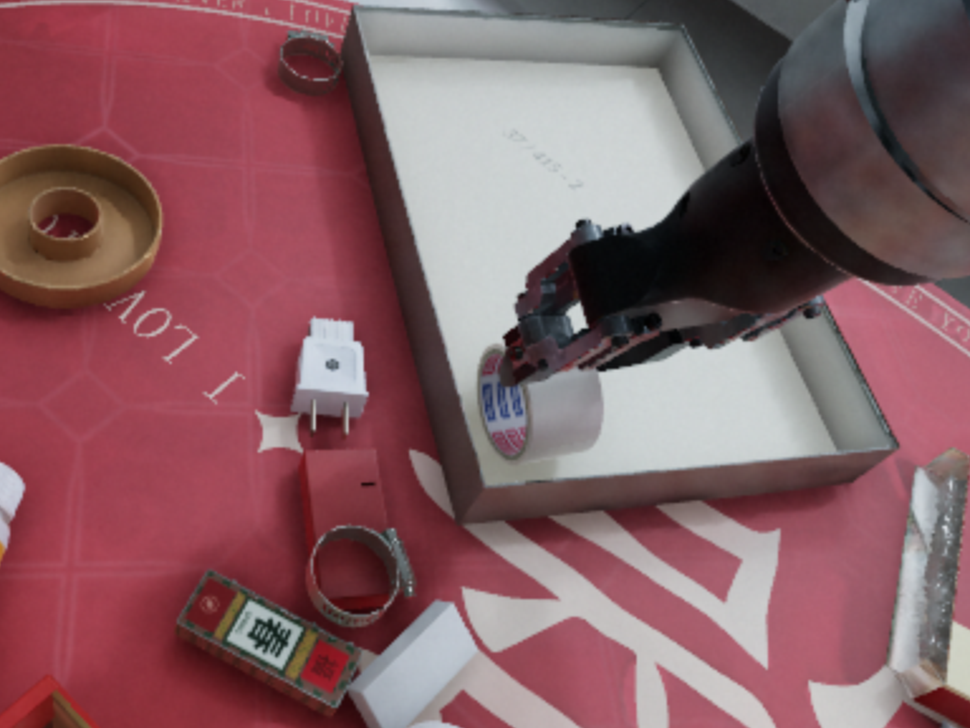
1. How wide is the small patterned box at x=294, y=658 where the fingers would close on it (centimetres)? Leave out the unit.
2.6
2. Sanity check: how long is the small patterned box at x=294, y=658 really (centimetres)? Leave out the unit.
6.6
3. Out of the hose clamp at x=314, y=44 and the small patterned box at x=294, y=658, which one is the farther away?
hose clamp
